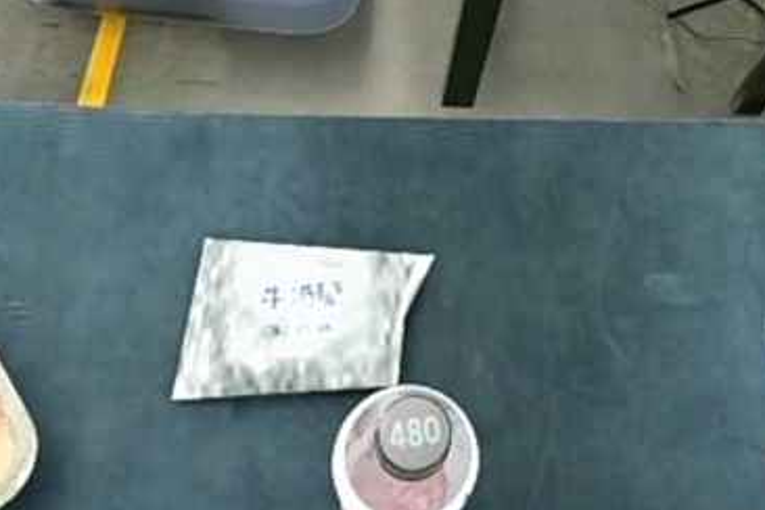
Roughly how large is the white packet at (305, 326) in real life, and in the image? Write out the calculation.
True size: about 14.0 cm
Opposite edges: (188, 318), (401, 334)
Apparent size = sqrt((401 - 188)^2 + (334 - 318)^2) = 214 px
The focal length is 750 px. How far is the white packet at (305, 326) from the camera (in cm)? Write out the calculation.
Depth = focal length * true size / apparent size = 750 * 14.0 / 214 = 49.1 cm
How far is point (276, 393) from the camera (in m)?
0.498
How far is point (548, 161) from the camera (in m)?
0.615
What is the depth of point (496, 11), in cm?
130.0
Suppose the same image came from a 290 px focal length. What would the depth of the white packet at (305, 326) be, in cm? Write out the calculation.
Depth = focal length * true size / apparent size = 290 * 14.0 / 214 = 19.0 cm
